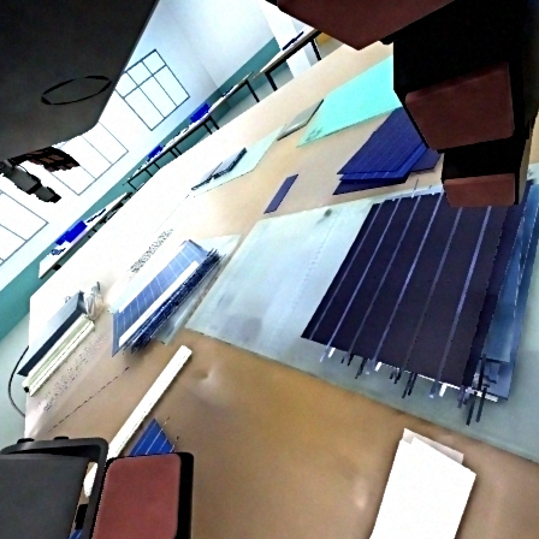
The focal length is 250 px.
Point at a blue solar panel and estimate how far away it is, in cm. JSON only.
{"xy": [183, 265], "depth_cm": 45.7}
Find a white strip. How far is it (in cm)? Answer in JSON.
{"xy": [437, 501], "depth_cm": 12.8}
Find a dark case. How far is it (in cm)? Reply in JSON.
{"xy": [76, 307], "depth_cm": 74.7}
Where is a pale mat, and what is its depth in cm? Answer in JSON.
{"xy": [223, 247], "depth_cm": 48.6}
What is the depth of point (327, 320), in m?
0.195
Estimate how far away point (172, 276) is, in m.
0.455
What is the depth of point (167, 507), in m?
0.073
